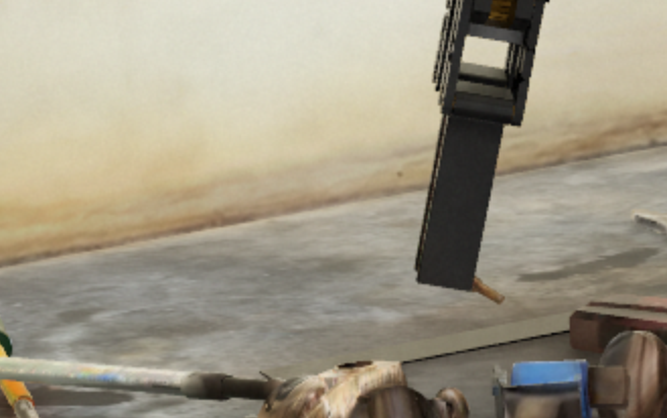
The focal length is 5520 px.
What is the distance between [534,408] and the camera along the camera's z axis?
7.488 feet

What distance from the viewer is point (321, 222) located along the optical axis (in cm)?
278.3

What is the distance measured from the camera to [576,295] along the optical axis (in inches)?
102.05

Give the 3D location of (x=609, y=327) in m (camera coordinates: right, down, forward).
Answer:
(0.123, 0.053, 2.468)

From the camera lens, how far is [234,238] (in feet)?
9.049

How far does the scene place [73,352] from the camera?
2542 millimetres

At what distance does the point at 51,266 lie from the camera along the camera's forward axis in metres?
2.720

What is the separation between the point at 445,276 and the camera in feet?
7.431

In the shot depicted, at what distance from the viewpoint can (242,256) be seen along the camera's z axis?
271.6 cm

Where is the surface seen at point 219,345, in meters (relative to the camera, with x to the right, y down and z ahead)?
(-0.052, 0.063, 2.536)

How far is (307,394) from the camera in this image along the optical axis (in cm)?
222.0
